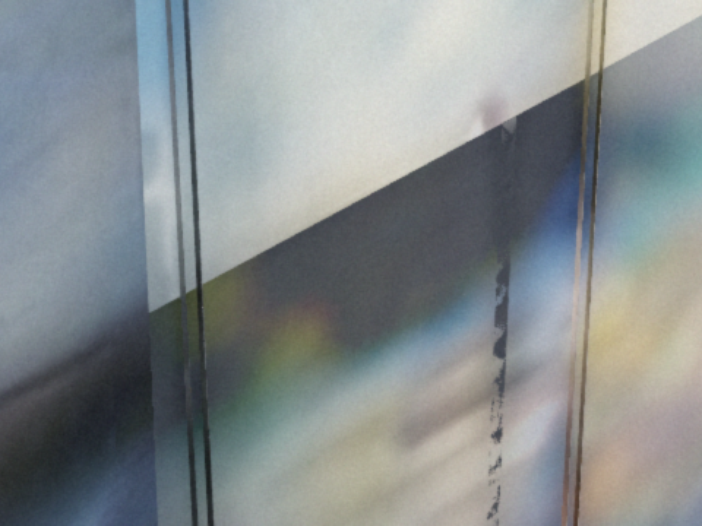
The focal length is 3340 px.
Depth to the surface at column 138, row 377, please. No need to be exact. Maybe 3.5 metres.
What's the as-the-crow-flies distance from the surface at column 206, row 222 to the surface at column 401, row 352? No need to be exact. approx 0.4 metres
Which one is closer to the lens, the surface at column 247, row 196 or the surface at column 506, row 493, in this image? The surface at column 247, row 196 is closer to the camera.
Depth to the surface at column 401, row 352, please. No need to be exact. Depth: 3.8 metres.
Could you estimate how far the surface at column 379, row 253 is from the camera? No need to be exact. The camera is 3.7 metres from the surface at column 379, row 253.
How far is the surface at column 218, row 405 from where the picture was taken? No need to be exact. Its depth is about 3.6 metres.
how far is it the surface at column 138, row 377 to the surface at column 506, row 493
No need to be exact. approx 0.8 metres
